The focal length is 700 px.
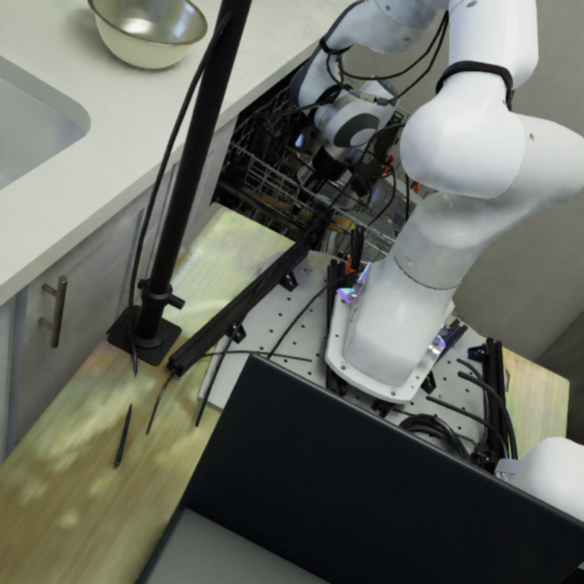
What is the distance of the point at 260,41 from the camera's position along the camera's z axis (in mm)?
1383

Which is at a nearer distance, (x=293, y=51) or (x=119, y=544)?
(x=119, y=544)

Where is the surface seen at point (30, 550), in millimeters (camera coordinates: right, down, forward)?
(-284, 281, 766)

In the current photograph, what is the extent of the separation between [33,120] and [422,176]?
66.3cm

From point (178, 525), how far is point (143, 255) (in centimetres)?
66.6

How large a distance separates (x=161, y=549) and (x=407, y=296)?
0.483 metres

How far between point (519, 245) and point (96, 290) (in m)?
1.311

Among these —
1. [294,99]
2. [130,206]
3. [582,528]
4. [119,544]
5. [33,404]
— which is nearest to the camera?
[582,528]

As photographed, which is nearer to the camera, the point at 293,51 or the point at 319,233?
the point at 293,51

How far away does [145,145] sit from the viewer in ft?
3.477

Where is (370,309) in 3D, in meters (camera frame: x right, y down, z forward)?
(0.112, 0.025, 1.000)

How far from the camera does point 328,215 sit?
1.479m

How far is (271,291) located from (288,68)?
512mm

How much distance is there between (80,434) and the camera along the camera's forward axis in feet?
2.866

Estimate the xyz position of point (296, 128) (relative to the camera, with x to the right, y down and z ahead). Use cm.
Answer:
(1.0, -39.4, 170.2)

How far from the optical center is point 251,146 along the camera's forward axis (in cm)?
174.4

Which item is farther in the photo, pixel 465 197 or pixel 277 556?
pixel 465 197

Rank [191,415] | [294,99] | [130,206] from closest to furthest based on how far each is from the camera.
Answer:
[191,415] → [130,206] → [294,99]

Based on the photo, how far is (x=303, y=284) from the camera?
1.165 meters

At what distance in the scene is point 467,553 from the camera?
0.654m

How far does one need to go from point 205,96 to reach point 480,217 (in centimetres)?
40.4

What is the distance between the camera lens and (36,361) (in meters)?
1.102

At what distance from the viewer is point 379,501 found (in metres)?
0.652
